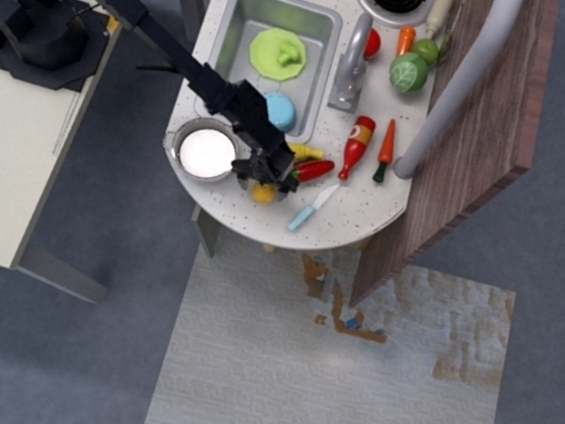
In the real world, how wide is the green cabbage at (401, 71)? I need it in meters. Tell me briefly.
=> Somewhere near 0.064 m.
